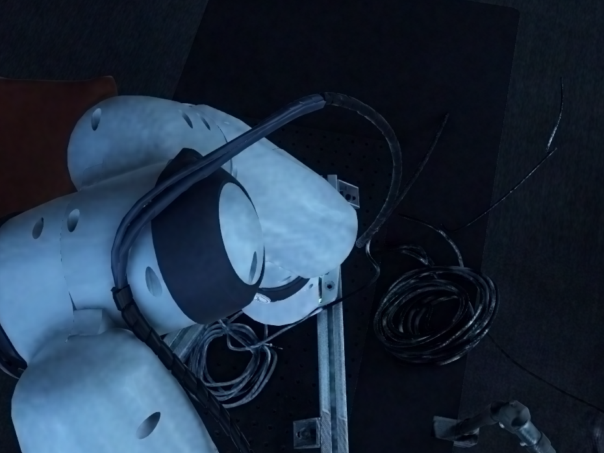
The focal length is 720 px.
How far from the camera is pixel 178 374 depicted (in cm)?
46.2

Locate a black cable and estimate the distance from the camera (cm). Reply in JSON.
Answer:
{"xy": [399, 355], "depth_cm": 111.6}

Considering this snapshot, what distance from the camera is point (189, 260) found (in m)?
0.437

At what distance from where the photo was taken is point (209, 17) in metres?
1.418

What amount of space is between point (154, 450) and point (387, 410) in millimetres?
731

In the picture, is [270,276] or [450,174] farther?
[450,174]

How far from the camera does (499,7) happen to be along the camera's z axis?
1400mm

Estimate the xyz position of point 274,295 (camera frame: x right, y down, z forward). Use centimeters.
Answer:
(-3.8, 9.4, 98.7)

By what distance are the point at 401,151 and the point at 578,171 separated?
1007 millimetres

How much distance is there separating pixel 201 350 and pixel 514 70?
149.9 centimetres

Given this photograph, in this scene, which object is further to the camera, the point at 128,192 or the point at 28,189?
the point at 28,189

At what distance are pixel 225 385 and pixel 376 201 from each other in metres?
0.395

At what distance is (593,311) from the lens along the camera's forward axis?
1903 millimetres

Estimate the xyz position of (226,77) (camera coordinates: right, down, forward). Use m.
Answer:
(-0.141, -0.281, 1.360)

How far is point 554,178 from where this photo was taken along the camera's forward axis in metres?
2.058

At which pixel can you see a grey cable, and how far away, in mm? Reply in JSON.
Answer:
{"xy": [201, 365], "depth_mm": 1114}

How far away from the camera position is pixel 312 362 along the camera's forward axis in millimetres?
1128

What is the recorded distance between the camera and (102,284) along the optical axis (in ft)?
1.475
